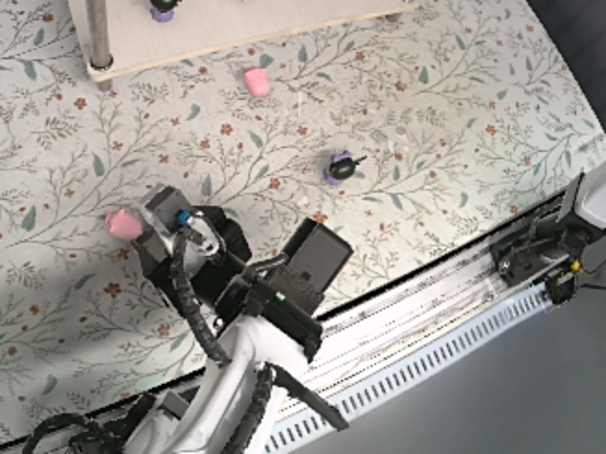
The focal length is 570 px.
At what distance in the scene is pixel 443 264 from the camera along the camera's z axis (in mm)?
774

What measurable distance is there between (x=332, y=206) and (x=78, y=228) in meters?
0.327

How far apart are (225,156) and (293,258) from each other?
0.280 m

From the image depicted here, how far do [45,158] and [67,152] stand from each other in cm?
3.0

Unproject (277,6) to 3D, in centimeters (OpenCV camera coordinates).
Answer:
(-3.1, -29.9, 73.0)

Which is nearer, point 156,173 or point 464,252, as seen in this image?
point 156,173

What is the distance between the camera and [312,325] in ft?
1.450

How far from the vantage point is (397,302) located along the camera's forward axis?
0.741 meters

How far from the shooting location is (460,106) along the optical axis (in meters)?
0.851

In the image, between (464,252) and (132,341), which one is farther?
(464,252)

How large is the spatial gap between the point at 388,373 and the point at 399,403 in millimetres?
43

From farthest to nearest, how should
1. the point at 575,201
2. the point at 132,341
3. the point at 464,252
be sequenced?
the point at 464,252, the point at 575,201, the point at 132,341

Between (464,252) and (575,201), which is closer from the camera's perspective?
(575,201)

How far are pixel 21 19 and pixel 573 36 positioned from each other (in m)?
0.959

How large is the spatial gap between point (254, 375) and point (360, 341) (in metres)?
0.389

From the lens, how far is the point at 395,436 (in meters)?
0.697

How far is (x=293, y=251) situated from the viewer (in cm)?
51.2

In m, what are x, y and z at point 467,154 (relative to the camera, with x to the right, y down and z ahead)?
(0.251, -0.106, 0.831)

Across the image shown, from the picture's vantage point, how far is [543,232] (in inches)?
30.46

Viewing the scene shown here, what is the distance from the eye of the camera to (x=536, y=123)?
88.8cm

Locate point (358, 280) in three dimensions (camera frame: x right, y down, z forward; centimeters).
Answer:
(7.2, 7.0, 73.3)

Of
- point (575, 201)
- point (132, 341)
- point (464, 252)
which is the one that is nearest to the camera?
point (132, 341)

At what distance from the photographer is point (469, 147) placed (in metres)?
0.836
